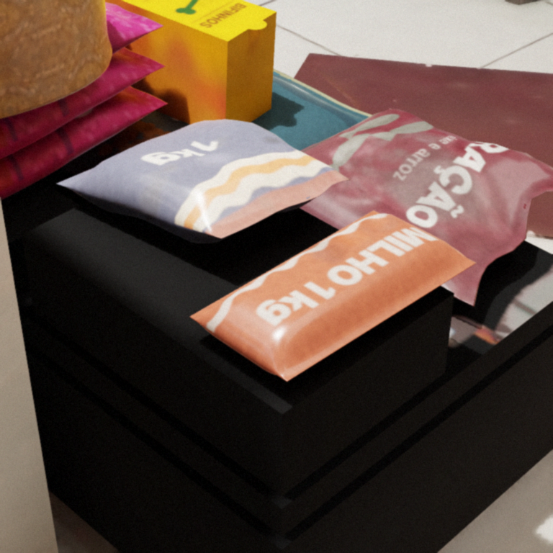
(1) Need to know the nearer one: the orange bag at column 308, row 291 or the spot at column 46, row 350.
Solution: The orange bag at column 308, row 291
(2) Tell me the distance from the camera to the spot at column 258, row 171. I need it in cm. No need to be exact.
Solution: 112 cm
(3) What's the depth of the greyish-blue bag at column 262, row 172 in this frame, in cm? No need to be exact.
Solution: 112 cm
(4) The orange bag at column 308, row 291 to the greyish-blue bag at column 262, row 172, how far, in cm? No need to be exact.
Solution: 16 cm
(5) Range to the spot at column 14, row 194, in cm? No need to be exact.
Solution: 131 cm
